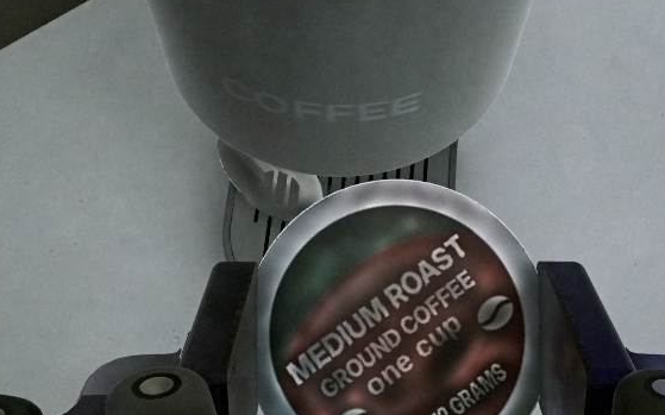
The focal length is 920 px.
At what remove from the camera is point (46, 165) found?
0.477m

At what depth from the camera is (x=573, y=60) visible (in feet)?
1.645

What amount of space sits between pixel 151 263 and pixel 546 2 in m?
0.260

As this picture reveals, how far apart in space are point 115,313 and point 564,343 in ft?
1.135

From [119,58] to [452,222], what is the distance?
38.6cm

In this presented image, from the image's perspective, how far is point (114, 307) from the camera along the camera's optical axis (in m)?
0.446

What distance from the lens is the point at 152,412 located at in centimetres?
10.4

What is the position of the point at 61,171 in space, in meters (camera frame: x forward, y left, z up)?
(0.476, 0.138, 0.018)

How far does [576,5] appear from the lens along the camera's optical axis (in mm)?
516

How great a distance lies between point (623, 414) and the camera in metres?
0.103

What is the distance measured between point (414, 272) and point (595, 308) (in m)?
0.030

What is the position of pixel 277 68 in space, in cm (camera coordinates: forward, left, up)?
(20.9, 1.2, 3.1)

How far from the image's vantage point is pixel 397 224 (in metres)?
0.151

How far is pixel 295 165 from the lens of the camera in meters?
0.253

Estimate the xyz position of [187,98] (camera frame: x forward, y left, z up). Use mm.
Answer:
(259, 40, 30)

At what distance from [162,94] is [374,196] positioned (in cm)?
36.1

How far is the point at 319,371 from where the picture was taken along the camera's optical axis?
148 mm
